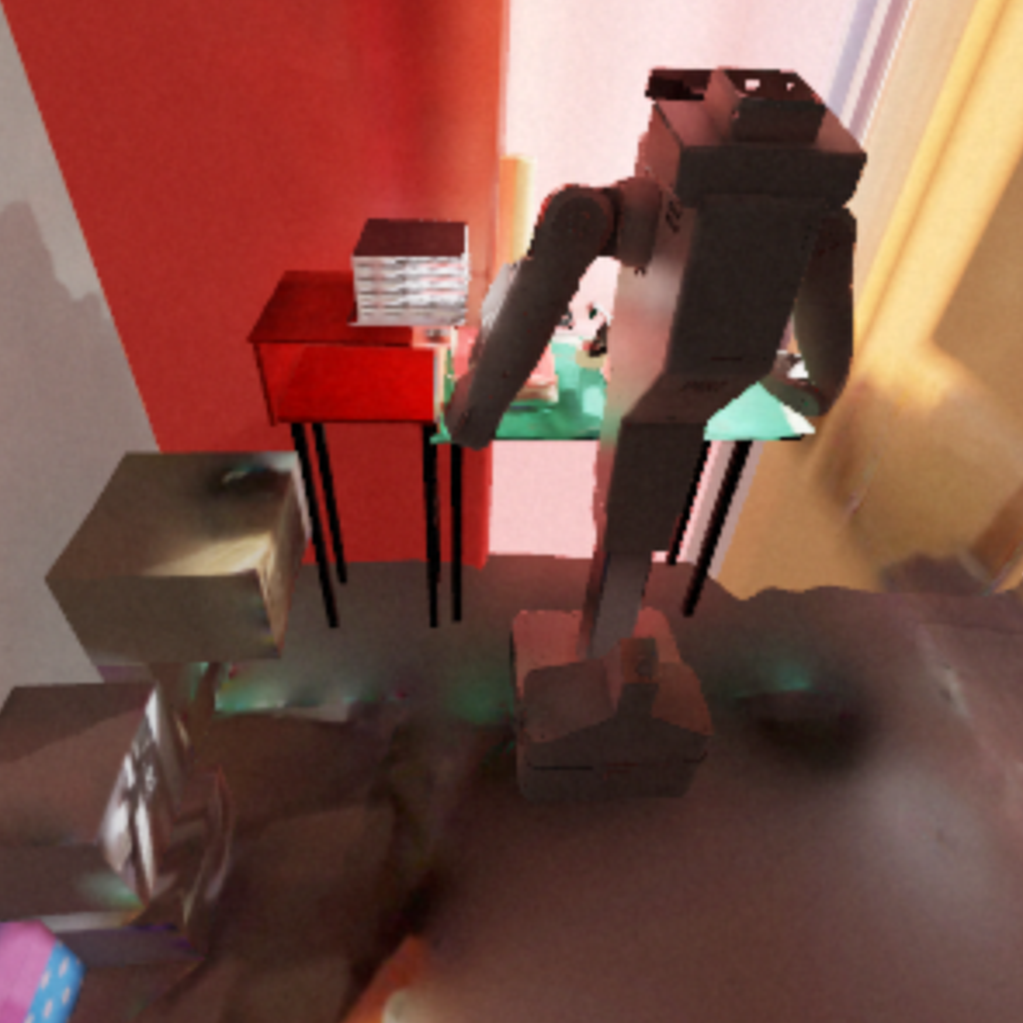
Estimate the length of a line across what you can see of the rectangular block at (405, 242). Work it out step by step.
Physical size: about 23.9 cm
Edge pixels: (357, 241), (464, 245)
Apparent size = sqrt((464 - 357)^2 + (245 - 241)^2) = 107 px
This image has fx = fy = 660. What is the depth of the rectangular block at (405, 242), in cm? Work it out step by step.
Depth = focal length * physical size / apparent size = 660 * 23.9 / 107 = 147.4 cm
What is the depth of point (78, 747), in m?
1.35
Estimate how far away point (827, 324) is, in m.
1.25
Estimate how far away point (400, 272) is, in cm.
143.2
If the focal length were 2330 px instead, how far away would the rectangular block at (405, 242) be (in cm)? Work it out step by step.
Depth = focal length * physical size / apparent size = 2330 * 23.9 / 107 = 520.4 cm
